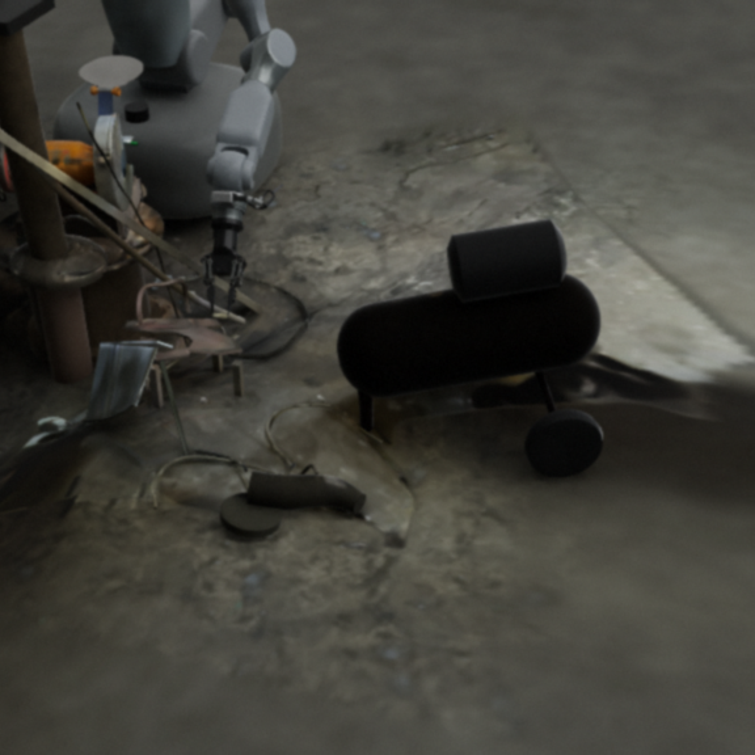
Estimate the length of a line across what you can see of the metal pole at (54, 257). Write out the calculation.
True span ≈ 18.5 cm
Edges: (13, 274), (95, 242)
Span in the image = √((95 - 13)² + (274 - 242)²) = 88 px
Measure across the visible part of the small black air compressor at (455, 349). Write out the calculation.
True span ≈ 47.5 cm
Edges: (337, 352), (593, 347)
Span in the image = √((593 - 337)² + (352 - 347)²) = 256 px
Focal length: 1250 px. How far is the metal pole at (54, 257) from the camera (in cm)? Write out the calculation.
Distance = focal length · true span / span in the image = 1250 · 18.5 / 88 = 262.8 cm
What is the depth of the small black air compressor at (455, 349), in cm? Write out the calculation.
Distance = focal length · true span / span in the image = 1250 · 47.5 / 256 = 231.9 cm
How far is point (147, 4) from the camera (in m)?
2.940
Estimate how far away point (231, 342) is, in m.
2.538
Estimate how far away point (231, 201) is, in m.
2.524
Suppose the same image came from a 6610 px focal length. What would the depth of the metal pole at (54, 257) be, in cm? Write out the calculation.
Distance = focal length · true span / span in the image = 6610 · 18.5 / 88 = 1389.6 cm
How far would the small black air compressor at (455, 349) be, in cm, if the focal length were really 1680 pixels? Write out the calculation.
Distance = focal length · true span / span in the image = 1680 · 47.5 / 256 = 311.7 cm
